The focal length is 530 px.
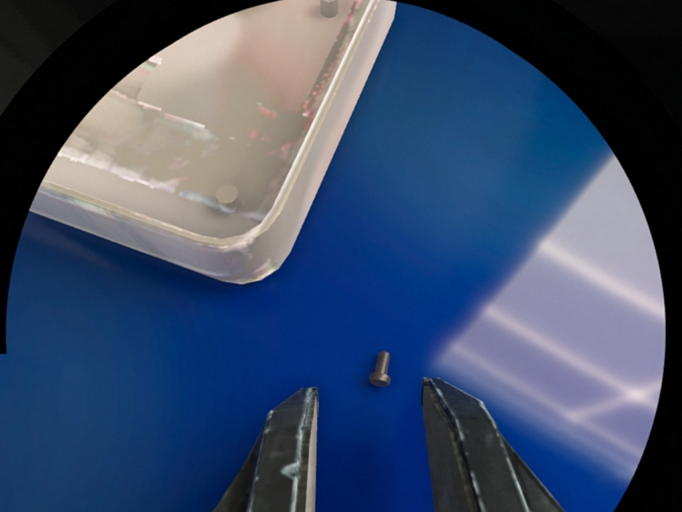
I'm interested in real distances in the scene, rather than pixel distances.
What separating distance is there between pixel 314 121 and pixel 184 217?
4.6 centimetres

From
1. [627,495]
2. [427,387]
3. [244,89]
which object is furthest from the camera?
[244,89]

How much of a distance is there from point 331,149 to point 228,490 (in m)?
0.09

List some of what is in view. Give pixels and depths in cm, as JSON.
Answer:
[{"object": "small screw", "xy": [375, 377], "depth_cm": 12.6}]

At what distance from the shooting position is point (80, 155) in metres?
0.15

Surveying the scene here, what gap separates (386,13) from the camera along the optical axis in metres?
0.16

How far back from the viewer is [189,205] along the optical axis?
146mm

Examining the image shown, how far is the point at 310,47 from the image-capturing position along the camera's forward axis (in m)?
0.17

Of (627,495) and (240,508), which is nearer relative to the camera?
(627,495)

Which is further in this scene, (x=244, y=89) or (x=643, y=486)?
(x=244, y=89)

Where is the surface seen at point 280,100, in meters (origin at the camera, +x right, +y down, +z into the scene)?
(-0.018, -0.047, 0.160)

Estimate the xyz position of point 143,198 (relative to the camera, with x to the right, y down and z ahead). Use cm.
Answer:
(-5.5, -1.6, 14.7)

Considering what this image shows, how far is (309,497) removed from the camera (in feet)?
0.26

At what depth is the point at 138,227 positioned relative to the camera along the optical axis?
4.74 inches

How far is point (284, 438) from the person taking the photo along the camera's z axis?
0.269ft

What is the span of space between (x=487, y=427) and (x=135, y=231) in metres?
0.09

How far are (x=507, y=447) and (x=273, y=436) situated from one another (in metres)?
0.04

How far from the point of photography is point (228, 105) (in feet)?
0.52
